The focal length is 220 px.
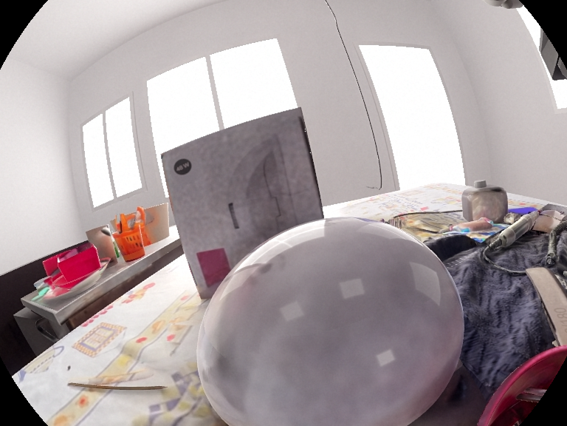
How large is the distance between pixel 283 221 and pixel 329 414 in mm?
211

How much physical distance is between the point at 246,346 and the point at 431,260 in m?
0.107

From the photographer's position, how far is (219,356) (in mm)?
93

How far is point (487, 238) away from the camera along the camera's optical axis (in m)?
0.198

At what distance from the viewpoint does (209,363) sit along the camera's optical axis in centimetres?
9.7

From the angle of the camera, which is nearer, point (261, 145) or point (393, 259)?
point (393, 259)

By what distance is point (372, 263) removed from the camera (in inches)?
3.76

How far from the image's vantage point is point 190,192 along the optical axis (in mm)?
267

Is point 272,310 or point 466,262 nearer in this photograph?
point 272,310

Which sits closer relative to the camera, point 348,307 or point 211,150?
point 348,307

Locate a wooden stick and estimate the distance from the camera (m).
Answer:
(136, 388), 0.117 m

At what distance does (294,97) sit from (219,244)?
145.2 centimetres

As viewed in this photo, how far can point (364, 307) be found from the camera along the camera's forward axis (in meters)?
0.081

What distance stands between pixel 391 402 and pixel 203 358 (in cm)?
10.3

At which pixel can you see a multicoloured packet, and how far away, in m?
(473, 231), 0.225 m

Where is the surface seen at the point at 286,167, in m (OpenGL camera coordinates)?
(0.004, 0.052, -0.249)

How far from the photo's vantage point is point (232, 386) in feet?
0.269

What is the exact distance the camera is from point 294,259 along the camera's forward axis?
4.35 inches

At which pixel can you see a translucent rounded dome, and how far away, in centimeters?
[347,347], 7.3 centimeters

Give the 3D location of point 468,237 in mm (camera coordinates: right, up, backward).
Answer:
(243, -33, -214)

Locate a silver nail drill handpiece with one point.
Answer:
(507, 234)
